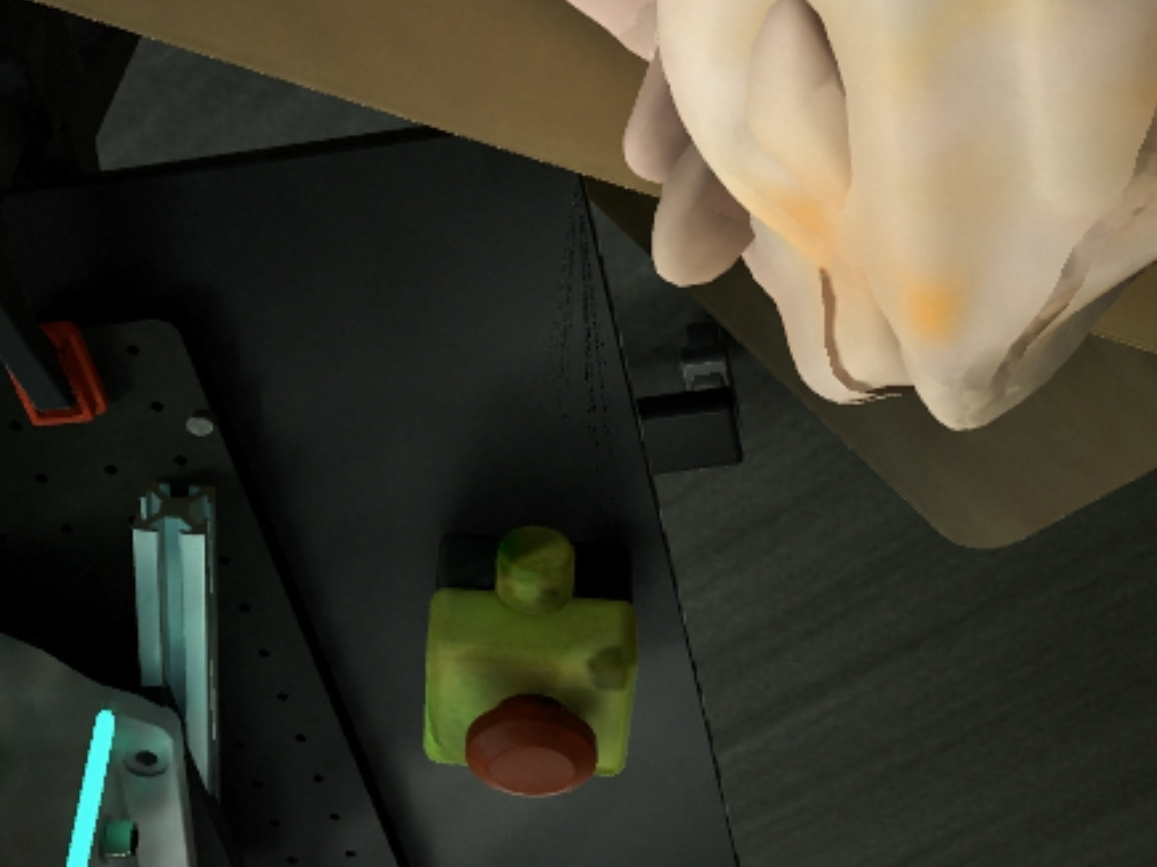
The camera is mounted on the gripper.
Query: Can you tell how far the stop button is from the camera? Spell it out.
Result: six hundred ninety-three millimetres
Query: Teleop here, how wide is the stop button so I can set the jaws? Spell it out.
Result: seventy-four millimetres
